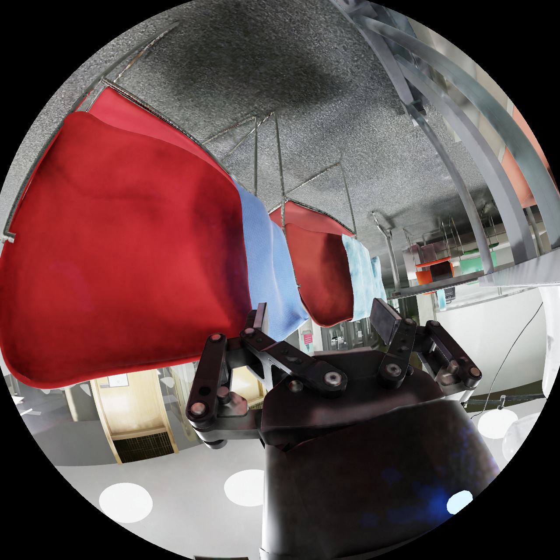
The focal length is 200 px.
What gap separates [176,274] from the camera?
18.9cm

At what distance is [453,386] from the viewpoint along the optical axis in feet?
0.205

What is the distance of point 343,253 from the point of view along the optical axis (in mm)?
627

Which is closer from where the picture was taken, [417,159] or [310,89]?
[310,89]

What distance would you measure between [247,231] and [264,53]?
24.80 inches

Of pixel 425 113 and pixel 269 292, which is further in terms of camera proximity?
pixel 425 113

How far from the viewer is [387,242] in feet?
5.444

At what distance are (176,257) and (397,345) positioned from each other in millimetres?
213

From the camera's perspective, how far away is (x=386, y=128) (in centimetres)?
64.1

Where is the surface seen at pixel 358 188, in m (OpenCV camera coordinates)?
(0.511, -0.596, 1.160)

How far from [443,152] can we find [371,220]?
1.334 meters

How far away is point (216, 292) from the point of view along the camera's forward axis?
225mm

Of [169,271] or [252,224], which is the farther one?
[252,224]

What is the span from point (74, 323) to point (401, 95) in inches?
36.42

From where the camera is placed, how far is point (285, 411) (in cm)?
6.1

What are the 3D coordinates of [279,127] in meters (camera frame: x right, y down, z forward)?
(-0.001, -0.623, 0.659)

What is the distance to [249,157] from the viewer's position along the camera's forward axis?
2.703 feet
